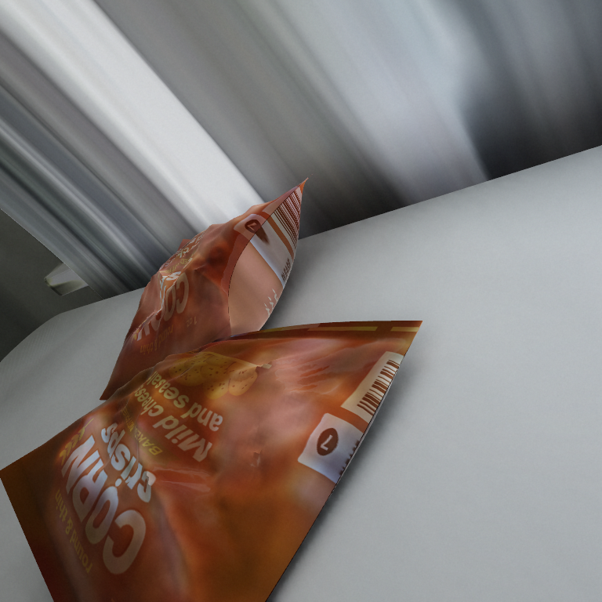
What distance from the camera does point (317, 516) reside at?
0.555 ft

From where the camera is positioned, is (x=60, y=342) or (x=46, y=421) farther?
(x=60, y=342)

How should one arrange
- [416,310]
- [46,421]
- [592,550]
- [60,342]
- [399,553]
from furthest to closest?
[60,342] > [46,421] > [416,310] > [399,553] > [592,550]

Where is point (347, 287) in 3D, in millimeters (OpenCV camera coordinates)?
(23, -7, 268)

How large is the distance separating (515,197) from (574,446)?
12.8 cm

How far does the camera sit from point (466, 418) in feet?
0.54

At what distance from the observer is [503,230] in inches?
8.77

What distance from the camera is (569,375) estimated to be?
154 millimetres

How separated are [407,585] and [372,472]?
39mm

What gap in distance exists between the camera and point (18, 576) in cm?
26.3

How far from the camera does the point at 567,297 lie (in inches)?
6.90

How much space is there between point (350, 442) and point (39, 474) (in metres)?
0.14

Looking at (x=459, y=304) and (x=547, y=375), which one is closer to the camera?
(x=547, y=375)

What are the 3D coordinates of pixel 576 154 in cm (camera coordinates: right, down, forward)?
(11.7, -6.2, 22.9)

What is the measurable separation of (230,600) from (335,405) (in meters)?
0.07

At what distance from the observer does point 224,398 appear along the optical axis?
194 mm

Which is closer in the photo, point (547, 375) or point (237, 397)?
point (547, 375)

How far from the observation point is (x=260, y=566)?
0.16 meters

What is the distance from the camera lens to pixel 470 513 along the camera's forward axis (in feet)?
0.47

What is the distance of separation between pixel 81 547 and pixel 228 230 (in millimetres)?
156

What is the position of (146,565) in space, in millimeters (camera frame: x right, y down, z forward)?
(-50, 85, 174)

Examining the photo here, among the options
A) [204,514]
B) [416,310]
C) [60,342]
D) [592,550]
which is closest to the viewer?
[592,550]

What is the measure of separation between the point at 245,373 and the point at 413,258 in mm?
100
